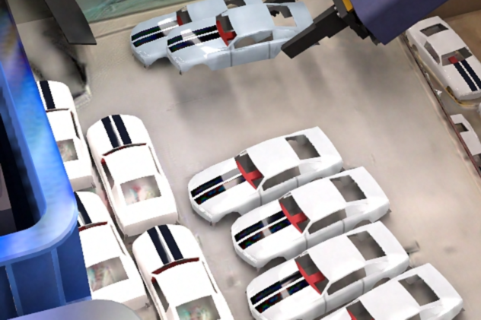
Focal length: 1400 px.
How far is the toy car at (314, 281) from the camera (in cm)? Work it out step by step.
Real size ≈ 13.3 cm
Edge pixels: (252, 312), (397, 241)
Apparent size = √((397 - 252)² + (312 - 241)²) = 161 px
Depth = focal length × real size / apparent size = 1400 × 13.3 / 161 = 115.7 cm
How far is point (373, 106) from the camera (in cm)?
125.8
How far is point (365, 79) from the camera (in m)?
1.28
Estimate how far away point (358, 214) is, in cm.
114.5
